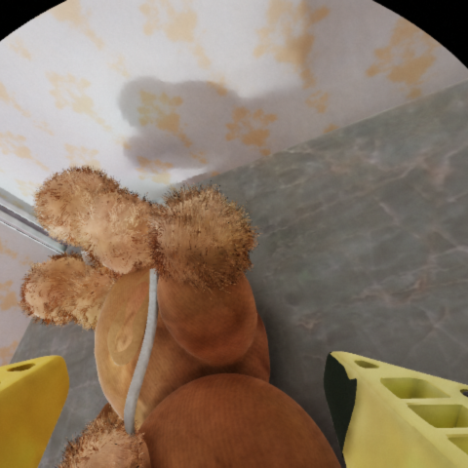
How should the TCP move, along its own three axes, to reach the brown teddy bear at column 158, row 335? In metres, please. Move the gripper 0.027 metres left, 0.039 metres down and 0.068 metres forward.
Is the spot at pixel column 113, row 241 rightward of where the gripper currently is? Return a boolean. False
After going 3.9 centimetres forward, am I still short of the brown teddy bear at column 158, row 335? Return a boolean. True
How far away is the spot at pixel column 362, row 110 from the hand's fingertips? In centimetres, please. I estimate 28.3 centimetres.
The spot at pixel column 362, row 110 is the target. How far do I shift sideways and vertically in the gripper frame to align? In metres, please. The alignment correction needed for the spot at pixel column 362, row 110 in the tool frame is 0.143 metres right and 0.092 metres up.
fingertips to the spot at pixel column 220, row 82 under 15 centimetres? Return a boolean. False
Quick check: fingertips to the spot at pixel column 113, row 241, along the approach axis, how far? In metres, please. Estimated 0.118 metres.
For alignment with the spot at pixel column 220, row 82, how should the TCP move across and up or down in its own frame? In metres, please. To center the spot at pixel column 220, row 82 on the tool axis, the gripper moves 0.010 metres right and 0.117 metres up.
